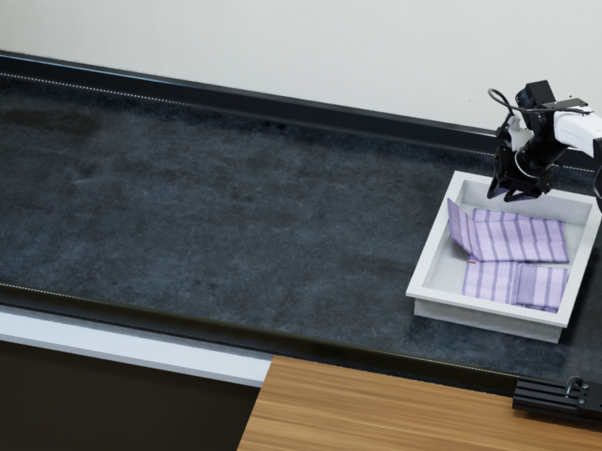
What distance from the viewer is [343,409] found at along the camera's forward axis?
4.26 metres

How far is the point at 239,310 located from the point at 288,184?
37.7cm

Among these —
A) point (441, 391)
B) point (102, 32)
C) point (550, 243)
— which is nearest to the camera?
point (441, 391)

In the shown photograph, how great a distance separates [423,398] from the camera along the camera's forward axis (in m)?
4.29

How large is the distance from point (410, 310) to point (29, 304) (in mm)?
666

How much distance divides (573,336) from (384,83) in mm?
680

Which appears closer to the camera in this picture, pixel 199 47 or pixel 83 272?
pixel 83 272

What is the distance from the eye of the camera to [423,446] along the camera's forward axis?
419.9cm

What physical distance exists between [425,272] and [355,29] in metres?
0.55

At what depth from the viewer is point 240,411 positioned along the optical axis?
4561 mm

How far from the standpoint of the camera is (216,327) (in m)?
4.42

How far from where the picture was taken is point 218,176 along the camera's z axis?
186.82 inches

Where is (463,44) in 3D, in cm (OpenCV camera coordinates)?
(29.8, -33.2, 471.3)

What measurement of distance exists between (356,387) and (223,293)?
1.052 feet

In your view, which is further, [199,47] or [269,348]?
[199,47]

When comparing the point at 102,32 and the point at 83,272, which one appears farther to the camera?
the point at 102,32

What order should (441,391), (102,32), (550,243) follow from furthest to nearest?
(102,32)
(550,243)
(441,391)

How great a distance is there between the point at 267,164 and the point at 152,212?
25.7 centimetres

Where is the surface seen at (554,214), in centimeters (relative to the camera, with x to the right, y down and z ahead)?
(45.9, -2.0, 465.0)

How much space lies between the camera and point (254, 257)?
14.960ft

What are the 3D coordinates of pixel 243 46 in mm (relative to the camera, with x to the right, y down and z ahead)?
(-108, -337, 4835)

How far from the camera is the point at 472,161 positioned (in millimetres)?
4804

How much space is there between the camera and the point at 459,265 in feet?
14.92
